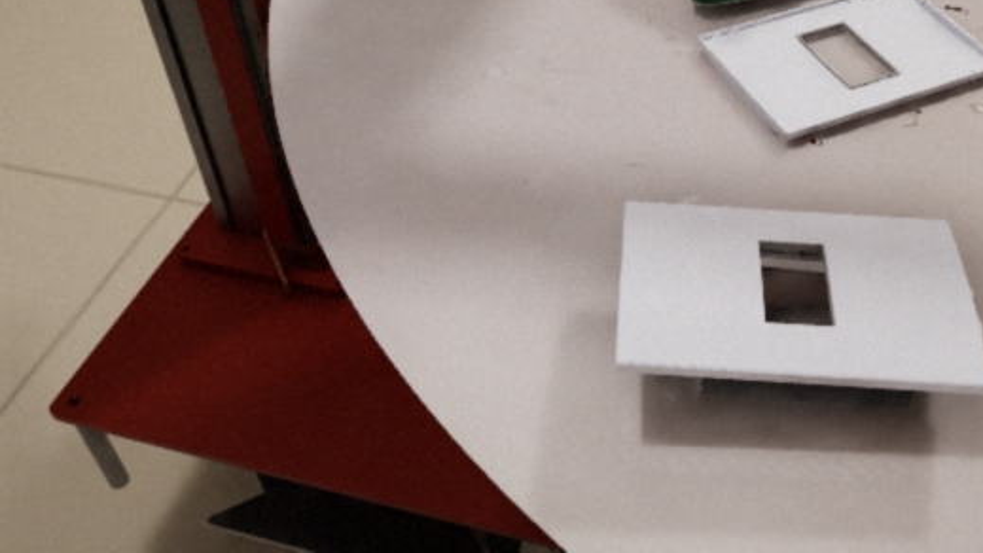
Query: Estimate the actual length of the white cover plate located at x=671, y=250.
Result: About 12.0 cm
